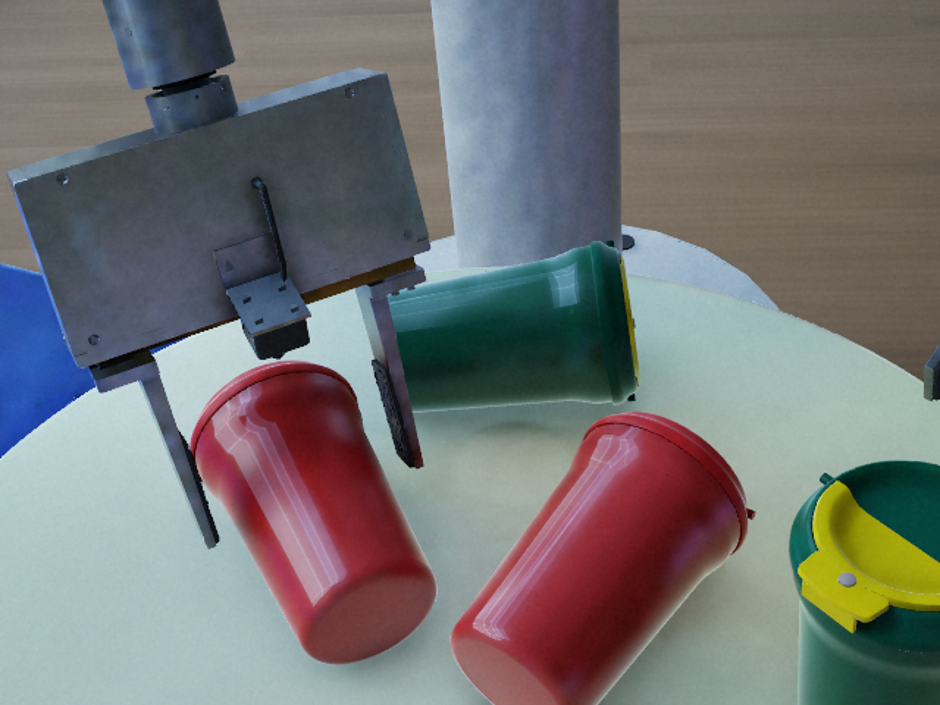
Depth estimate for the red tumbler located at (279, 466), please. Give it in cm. 65.7 centimeters
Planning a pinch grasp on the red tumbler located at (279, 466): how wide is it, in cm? 7.2 centimeters
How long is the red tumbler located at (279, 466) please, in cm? 14.0 centimeters
